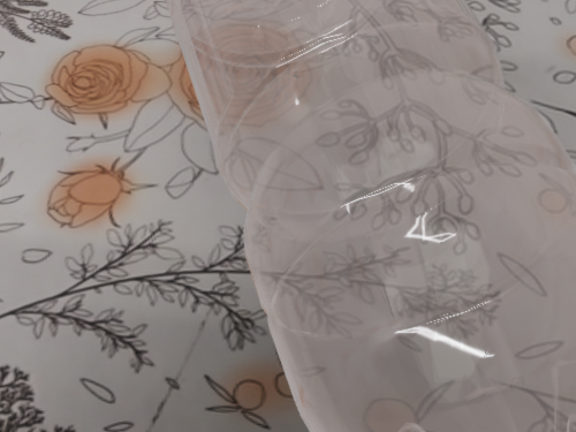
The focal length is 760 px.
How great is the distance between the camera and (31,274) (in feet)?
0.59

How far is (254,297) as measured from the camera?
0.581 ft

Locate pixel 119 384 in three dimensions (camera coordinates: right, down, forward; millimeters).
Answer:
(-37, 37, 166)

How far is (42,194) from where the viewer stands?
0.19 m

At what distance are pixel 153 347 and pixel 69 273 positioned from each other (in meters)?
0.03

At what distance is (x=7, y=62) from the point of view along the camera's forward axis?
0.708 ft

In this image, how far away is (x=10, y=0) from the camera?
0.752 feet

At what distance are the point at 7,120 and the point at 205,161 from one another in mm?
58

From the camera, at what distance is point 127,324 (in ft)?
0.57

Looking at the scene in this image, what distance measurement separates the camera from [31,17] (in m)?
0.23

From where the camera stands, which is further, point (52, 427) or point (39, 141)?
point (39, 141)

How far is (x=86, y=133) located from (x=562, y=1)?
0.473 feet

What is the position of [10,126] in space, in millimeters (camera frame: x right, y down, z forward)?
(-76, -25, 204)

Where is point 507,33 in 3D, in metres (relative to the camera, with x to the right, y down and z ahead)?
(0.063, -0.053, 0.220)

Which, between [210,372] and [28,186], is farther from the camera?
[28,186]

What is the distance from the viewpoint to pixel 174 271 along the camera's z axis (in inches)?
7.11

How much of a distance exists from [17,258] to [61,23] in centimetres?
8.0

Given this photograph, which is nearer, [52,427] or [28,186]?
[52,427]

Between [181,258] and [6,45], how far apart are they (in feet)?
0.30

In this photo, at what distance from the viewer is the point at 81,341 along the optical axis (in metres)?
0.17

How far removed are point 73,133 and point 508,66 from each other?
0.401 ft
